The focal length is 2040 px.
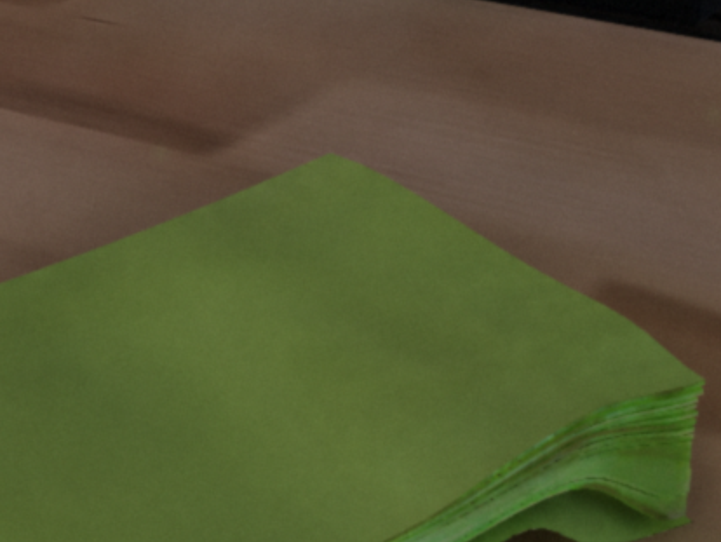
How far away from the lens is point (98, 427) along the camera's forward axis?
0.726 feet

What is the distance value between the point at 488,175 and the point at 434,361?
0.291 feet

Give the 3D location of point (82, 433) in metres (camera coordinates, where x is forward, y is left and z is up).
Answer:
(0.221, 0.030, -0.018)

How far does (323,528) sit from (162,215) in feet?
0.32

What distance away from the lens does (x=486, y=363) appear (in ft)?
0.71

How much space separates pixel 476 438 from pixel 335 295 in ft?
0.12

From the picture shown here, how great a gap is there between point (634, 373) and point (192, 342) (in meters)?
0.05

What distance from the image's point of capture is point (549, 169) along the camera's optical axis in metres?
0.31

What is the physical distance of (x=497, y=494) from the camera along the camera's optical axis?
8.03 inches

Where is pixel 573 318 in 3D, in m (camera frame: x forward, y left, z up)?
(0.223, -0.023, -0.005)

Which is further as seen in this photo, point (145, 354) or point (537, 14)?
point (537, 14)

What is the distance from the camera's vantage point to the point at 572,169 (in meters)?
0.31

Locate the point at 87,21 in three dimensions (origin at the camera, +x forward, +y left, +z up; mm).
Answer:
(370, 50, 46)

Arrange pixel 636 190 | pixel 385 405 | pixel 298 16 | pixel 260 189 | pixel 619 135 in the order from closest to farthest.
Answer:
1. pixel 385 405
2. pixel 260 189
3. pixel 636 190
4. pixel 619 135
5. pixel 298 16

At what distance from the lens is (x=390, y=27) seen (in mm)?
367

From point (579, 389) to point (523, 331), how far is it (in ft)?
0.04

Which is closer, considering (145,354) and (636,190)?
(145,354)

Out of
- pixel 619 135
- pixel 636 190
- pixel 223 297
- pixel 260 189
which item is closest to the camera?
pixel 223 297

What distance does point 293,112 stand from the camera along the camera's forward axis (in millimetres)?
328

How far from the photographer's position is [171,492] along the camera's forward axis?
0.21 meters

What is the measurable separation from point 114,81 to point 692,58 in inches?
3.90

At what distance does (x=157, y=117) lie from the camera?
326 mm
